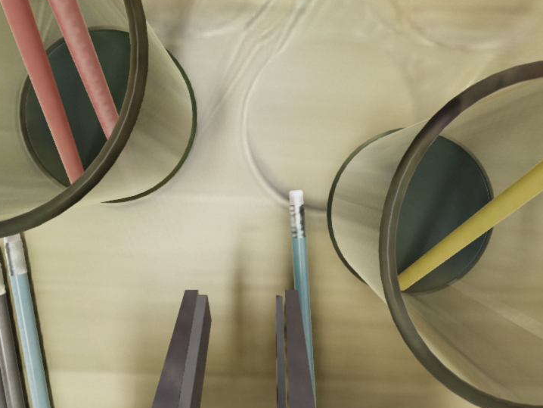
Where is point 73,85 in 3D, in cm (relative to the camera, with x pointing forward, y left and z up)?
(18.3, 9.5, 5.6)

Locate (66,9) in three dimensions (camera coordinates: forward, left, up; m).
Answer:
(0.103, 0.055, 0.053)

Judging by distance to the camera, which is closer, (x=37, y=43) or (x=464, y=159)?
(x=37, y=43)

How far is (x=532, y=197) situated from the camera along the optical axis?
120 millimetres

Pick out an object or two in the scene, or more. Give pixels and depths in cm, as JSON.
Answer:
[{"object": "blue pencil", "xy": [17, 282], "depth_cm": 18.3}, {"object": "red pencil", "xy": [18, 23], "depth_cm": 11.0}]

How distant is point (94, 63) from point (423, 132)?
0.328 feet

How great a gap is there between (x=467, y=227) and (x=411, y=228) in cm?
5.1

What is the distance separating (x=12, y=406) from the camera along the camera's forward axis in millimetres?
187

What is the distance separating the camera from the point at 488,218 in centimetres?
13.3

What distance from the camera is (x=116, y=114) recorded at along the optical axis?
0.142 meters

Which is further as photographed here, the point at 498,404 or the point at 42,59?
the point at 42,59

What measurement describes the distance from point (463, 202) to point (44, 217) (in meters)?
0.181

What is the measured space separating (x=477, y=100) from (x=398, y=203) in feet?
0.103

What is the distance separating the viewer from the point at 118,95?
18.4 cm

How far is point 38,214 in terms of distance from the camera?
3.58 inches

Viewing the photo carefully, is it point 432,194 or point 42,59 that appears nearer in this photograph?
point 42,59

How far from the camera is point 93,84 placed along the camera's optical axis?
126 mm

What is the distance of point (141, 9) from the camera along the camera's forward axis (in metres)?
0.090
